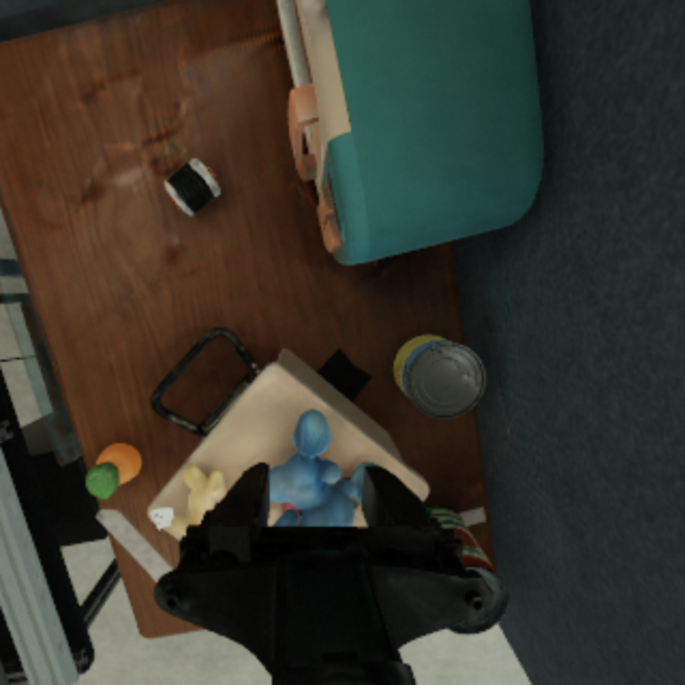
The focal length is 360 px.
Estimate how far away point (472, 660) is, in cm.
116.7
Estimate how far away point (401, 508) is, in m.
0.13
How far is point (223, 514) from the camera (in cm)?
12.5
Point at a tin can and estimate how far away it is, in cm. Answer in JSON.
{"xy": [437, 382], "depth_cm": 29.5}
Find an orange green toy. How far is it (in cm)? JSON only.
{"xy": [103, 482], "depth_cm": 31.9}
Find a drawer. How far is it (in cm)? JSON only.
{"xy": [183, 362], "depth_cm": 30.5}
